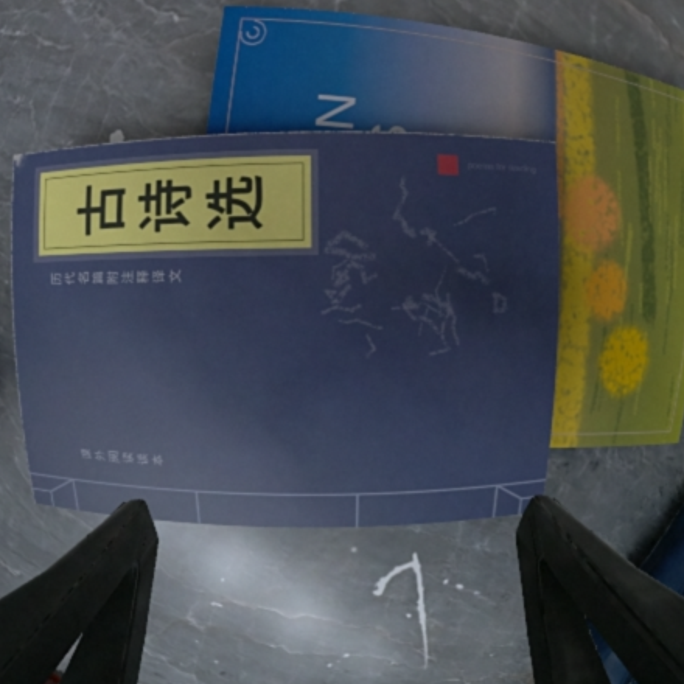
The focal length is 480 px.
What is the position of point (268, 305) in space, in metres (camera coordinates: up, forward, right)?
(0.011, 0.139, -0.022)

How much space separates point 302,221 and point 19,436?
0.490ft

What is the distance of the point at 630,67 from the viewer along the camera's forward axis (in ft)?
0.532

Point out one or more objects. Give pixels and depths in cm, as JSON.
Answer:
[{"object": "dark blue book", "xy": [218, 369], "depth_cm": 14.1}]

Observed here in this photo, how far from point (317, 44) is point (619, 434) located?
0.183 m

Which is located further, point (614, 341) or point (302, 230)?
point (614, 341)

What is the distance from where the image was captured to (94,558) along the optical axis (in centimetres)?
7.2

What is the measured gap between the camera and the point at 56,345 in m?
0.138

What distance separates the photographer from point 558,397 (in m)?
0.163

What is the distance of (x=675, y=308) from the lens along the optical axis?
161 millimetres

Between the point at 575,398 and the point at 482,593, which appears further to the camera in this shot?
the point at 482,593

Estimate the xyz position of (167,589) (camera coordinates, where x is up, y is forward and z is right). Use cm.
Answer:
(-10.8, 17.9, -7.3)

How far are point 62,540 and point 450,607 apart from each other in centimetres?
17.1

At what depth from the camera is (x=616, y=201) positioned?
154 mm

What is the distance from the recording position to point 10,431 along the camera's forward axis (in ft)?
0.551

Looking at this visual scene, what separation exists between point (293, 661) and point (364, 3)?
0.281m

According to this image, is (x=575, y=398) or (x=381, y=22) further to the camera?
(x=575, y=398)

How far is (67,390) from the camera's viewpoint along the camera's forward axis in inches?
5.50
